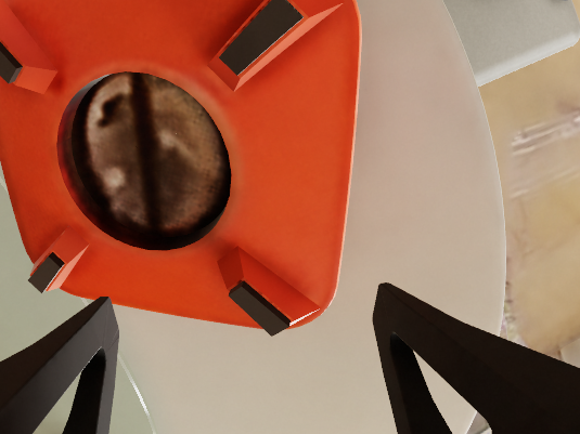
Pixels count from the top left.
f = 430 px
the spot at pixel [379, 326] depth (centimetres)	11.6
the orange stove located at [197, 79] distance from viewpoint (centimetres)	14.8
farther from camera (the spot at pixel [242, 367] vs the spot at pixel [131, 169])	spot at pixel [242, 367]
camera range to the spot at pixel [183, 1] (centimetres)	13.6
